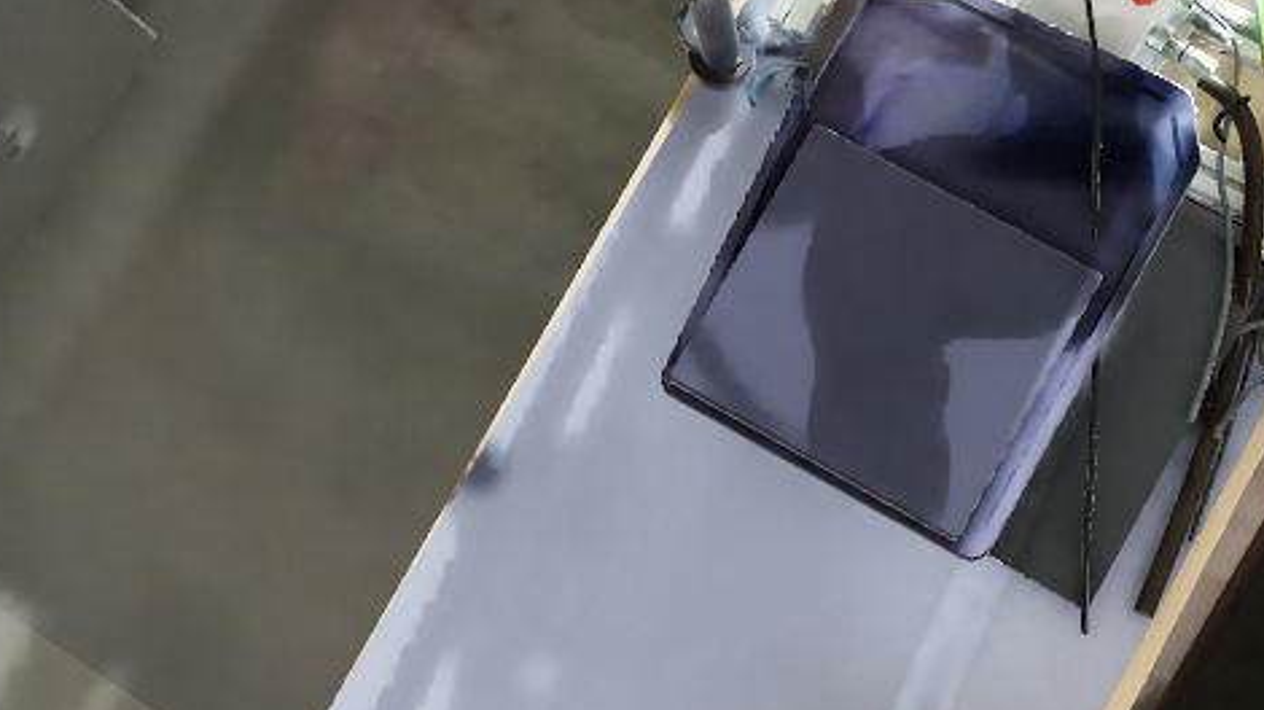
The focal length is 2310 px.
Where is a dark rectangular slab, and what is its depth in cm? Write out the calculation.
Position in the image: (829, 361)
Edge pixels: (742, 249), (1029, 408)
Size in the image = √((1029 - 742)² + (408 - 249)²) = 328 px
Actual size ≈ 25.9 cm
Distance = focal length × actual size / size in the image = 2310 × 25.9 / 328 = 182.4 cm
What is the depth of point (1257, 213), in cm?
196.1
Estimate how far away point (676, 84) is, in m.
2.90
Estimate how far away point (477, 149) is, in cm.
291.5
